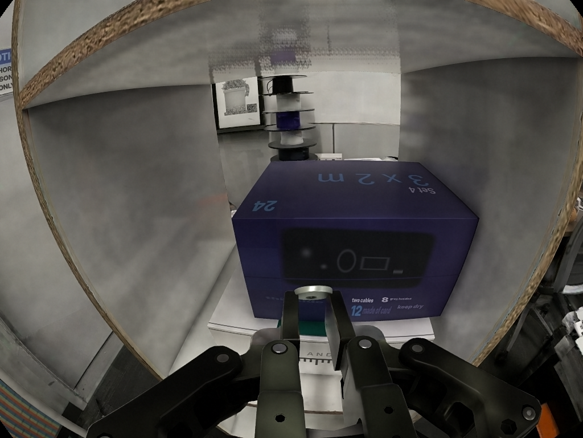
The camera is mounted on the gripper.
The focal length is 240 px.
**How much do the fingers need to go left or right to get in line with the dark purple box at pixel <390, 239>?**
56 mm to the right

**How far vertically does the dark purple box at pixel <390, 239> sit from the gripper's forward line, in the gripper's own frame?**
22 mm up

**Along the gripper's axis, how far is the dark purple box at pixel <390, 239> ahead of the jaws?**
~42 mm

